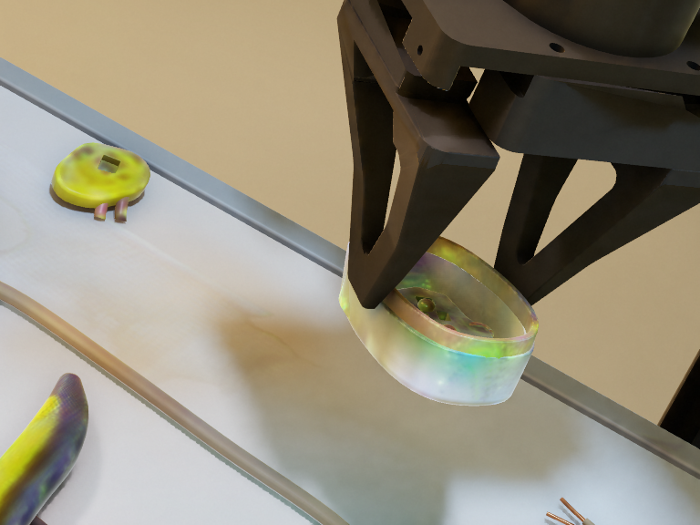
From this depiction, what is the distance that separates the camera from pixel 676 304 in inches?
87.46

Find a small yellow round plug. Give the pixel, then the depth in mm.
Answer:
(88, 166), 673 mm

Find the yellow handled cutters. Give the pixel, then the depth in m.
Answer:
(33, 466), 0.546 m

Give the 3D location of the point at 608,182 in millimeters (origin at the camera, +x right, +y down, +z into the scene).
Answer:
(309, -95, 2392)

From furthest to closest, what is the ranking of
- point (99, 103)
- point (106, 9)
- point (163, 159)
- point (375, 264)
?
point (106, 9) > point (99, 103) > point (163, 159) > point (375, 264)

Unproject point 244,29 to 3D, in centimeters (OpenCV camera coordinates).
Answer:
(-12.6, -27.8, 239.2)

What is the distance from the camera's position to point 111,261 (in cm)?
65.3

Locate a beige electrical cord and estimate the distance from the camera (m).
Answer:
[23, 305], 0.612 m

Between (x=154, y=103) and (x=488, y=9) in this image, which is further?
(x=154, y=103)

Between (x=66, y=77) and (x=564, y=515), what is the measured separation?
161.4cm

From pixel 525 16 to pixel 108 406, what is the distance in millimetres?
192

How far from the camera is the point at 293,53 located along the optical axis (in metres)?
2.39

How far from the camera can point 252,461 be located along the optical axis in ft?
1.93

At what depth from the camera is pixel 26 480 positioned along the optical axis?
1.775 feet

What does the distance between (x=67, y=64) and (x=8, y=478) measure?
1693mm

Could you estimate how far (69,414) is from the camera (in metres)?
0.57

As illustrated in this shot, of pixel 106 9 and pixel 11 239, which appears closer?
pixel 11 239

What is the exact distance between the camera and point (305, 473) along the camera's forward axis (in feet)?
1.97

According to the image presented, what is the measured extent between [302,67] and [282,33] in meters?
0.07

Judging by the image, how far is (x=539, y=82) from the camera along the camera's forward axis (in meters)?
0.47
